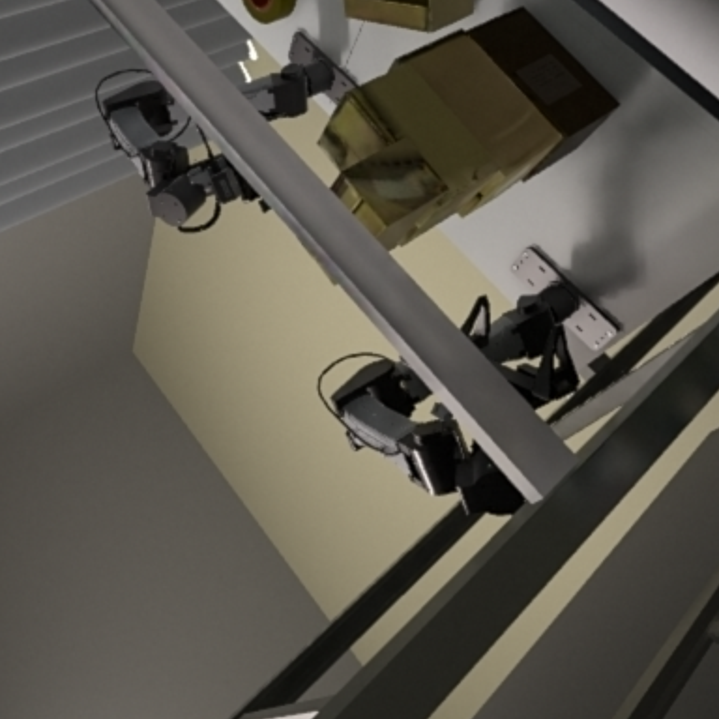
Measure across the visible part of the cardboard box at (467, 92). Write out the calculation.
Physical size ≈ 22.0 cm
Edges: (440, 37), (514, 185)
Size in pixels = √((514 - 440)² + (185 - 37)²) = 165 px
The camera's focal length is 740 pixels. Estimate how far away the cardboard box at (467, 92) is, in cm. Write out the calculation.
Depth = focal length × physical size / size in pixels = 740 × 22.0 / 165 = 98.7 cm
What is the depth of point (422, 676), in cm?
50.0
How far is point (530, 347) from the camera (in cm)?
115.1
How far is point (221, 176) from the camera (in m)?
1.009
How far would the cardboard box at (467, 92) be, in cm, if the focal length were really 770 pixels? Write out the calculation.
Depth = focal length × physical size / size in pixels = 770 × 22.0 / 165 = 102.7 cm
